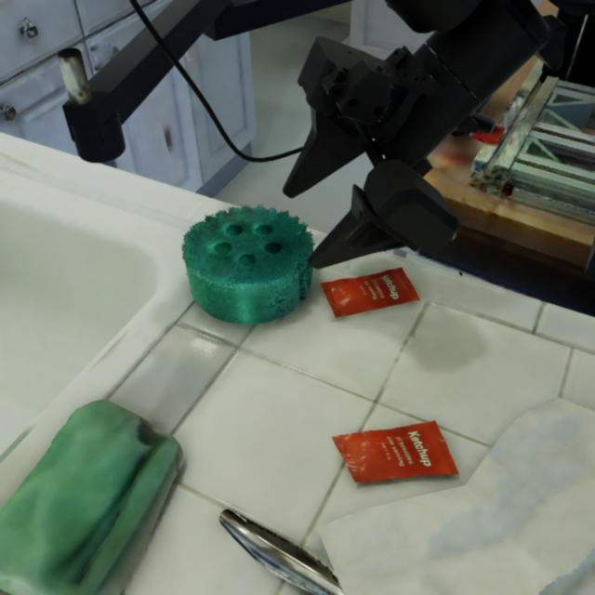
Measured from the camera, the farther of the red ketchup packet at pixel 404,461 and the green round scrubber at pixel 249,279 is the green round scrubber.
The distance separating the spot at 435,72 and the green round scrubber at pixel 249,279 is roughly 18.9 cm.
Subtracting the depth of the metal utensil at pixel 309,568 from that of the spot at 546,390 gives 9.3 cm.
Seen from the camera, the spot at 238,318 lies at a depth of 47.1 cm.
The spot at 435,72 has a depth from the camera of 39.4 cm.
The estimated distance from the red ketchup packet at pixel 404,461 to the metal utensil at pixel 309,568 is 9.0 cm.
Taking depth into account, the spot at 511,33 and the spot at 546,390 are 23.5 cm apart.
